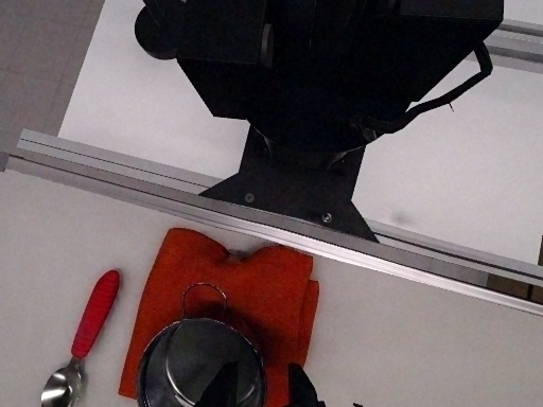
Check whether the red handled utensil seen at (66, 388) lies at a greater depth than the spot at (234, 114). Answer: yes
Depth estimate for the spot at (345, 332), please. (in cm) Answer: 20.2 centimetres
Any idea how far the spot at (403, 381) is from the red handled utensil seen at (66, 388)? (in cm) Answer: 30.9 centimetres
Range to the spot at (403, 381)? (in cm) Answer: 19.4 centimetres
the spot at (146, 406) or the spot at (5, 77) nearer to camera Answer: the spot at (146, 406)
Tell me the distance from the camera to the spot at (1, 37). (in cm) Answer: 115.3 centimetres
